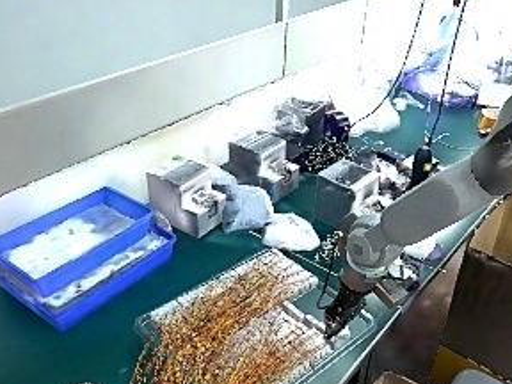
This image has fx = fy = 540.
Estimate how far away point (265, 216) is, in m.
1.502
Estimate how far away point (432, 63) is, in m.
2.382
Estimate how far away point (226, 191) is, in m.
1.534
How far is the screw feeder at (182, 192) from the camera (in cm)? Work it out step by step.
True size ≈ 23.1 cm
Opposite edges: (165, 161), (205, 232)
Size in the image = sqrt((205 - 165)^2 + (232 - 161)^2) = 81 px
Distance from the camera = focal length * true size / size in the image = 540 * 23.1 / 81 = 154.0 cm
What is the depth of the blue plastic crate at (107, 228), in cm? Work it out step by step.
True size ≈ 37.7 cm
Opposite edges: (12, 294), (144, 204)
Size in the image = sqrt((144 - 12)^2 + (294 - 204)^2) = 160 px
Distance from the camera = focal length * true size / size in the image = 540 * 37.7 / 160 = 127.2 cm
